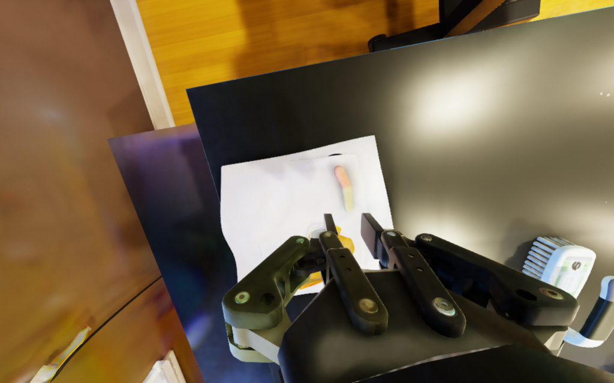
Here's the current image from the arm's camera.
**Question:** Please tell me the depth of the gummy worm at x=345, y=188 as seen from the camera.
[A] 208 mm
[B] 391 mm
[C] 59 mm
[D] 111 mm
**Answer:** [A]

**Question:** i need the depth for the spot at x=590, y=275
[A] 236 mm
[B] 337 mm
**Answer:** [A]

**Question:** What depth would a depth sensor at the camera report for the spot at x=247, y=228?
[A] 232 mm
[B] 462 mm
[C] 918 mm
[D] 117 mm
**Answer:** [A]

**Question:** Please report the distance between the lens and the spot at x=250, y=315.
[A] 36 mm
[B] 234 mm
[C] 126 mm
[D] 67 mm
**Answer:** [D]

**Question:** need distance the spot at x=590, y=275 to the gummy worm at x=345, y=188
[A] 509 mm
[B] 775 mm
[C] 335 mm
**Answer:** [C]

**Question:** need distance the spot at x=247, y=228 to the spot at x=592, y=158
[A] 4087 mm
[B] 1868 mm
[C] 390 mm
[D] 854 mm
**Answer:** [C]

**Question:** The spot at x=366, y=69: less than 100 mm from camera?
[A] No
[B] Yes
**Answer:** [A]

